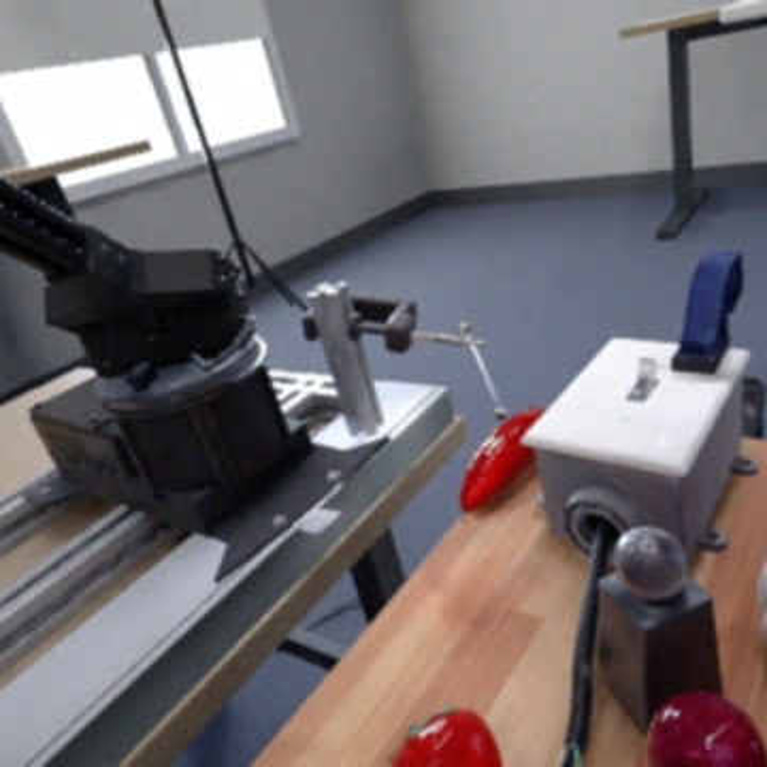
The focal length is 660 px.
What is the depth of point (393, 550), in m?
0.621
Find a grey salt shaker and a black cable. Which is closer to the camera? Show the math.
Grey salt shaker: at (646, 635), depth ~ 21.9 cm
Black cable: at (591, 591), depth ~ 28.3 cm
Comparison: 21.9 < 28.3
Closer: grey salt shaker
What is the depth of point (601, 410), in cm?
33.1
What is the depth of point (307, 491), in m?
0.405
